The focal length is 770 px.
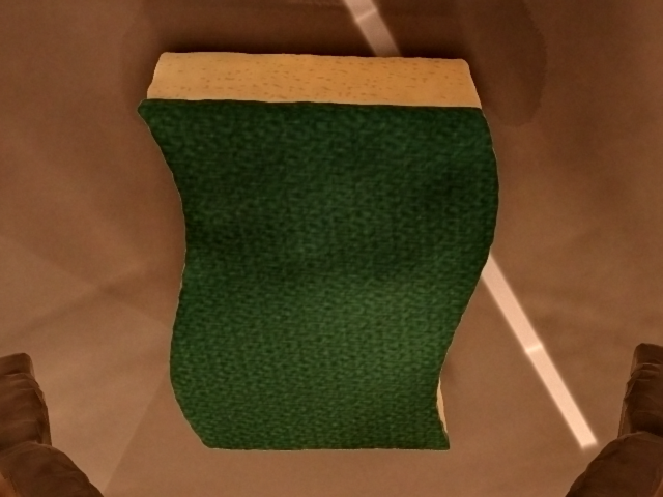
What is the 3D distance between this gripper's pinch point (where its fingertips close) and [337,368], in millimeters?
35

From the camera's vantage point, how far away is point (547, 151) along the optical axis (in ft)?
0.63

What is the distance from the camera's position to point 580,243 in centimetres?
20.9

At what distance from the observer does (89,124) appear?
186 mm

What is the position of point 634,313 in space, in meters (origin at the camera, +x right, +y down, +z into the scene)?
(0.088, 0.019, 0.226)

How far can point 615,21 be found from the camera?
0.17 meters

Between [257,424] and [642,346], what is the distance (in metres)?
0.11

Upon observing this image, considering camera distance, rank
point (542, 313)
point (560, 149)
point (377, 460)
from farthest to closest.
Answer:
point (377, 460) > point (542, 313) > point (560, 149)

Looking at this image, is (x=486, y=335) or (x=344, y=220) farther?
(x=486, y=335)

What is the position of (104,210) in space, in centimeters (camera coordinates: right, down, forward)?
(-5.9, -1.0, 20.2)

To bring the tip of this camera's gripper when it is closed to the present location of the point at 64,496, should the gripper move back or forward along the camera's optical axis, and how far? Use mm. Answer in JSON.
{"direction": "back", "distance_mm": 70}

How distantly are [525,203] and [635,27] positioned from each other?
0.166 feet

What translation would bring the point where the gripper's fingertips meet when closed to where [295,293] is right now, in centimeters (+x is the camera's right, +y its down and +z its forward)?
(-0.9, -1.4, 1.8)

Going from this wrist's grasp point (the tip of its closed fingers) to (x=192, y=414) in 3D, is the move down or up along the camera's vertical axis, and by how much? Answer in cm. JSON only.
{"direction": "down", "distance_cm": 2.1}

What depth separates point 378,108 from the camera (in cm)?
15.4

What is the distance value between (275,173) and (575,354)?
124 millimetres

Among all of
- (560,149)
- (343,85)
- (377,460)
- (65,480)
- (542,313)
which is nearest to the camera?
(65,480)

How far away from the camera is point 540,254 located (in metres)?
0.21

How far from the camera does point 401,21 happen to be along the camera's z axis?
0.17 m

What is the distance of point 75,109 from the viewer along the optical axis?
0.602 ft

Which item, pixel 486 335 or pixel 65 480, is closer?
pixel 65 480

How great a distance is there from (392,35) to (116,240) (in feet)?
0.30

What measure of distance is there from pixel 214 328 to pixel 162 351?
5.2cm

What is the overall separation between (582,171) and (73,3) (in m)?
0.13

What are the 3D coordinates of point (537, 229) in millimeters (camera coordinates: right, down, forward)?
(55, -5, 206)

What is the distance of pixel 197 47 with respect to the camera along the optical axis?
0.17m
